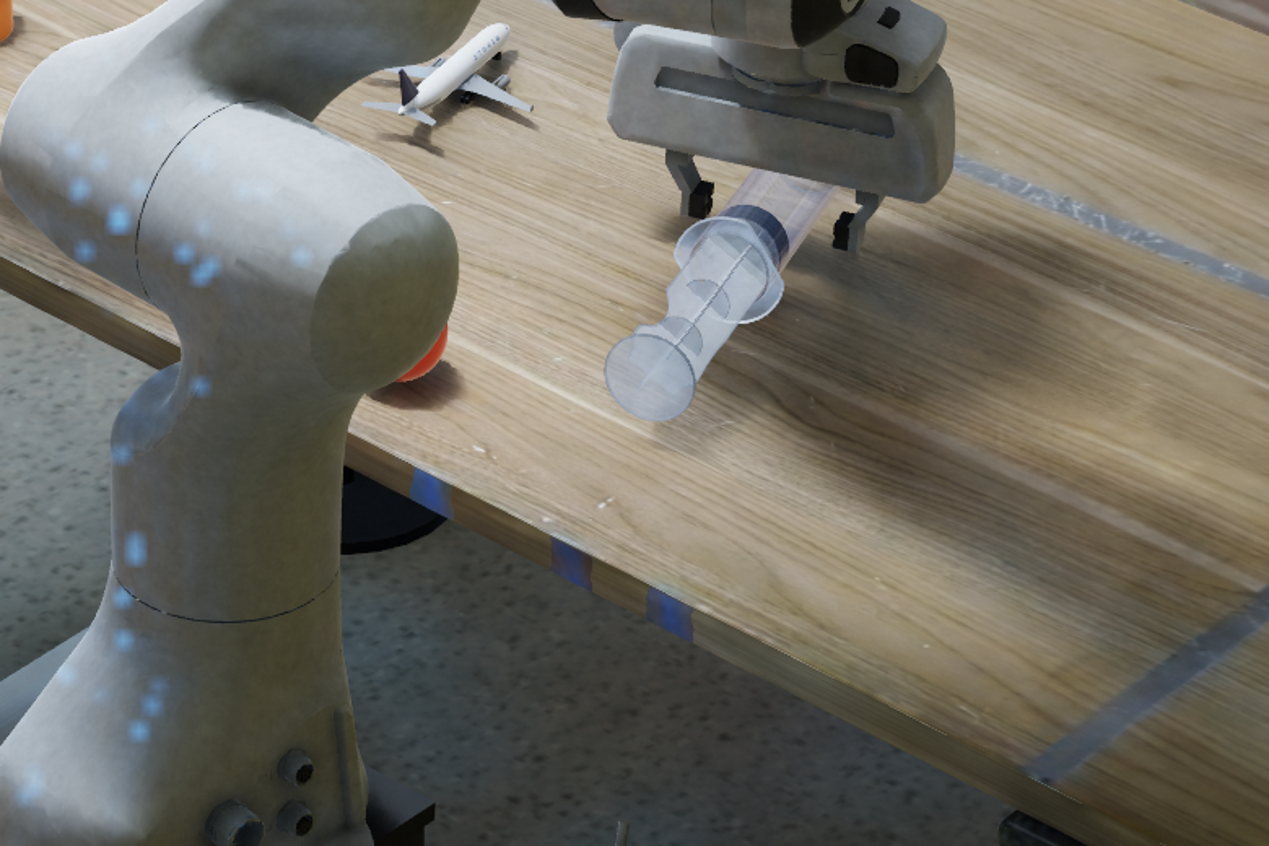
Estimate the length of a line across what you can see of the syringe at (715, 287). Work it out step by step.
Actual size ≈ 5.6 cm
Edges: (678, 264), (762, 317)
Size in pixels = √((762 - 678)² + (317 - 264)²) = 99 px
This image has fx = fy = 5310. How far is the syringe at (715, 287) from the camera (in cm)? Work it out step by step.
Depth = focal length · actual size / size in pixels = 5310 · 5.6 / 99 = 300.4 cm
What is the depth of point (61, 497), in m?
4.45
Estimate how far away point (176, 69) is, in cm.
244.3
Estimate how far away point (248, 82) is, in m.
2.46
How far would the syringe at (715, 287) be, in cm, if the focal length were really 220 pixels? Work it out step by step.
Depth = focal length · actual size / size in pixels = 220 · 5.6 / 99 = 12.4 cm
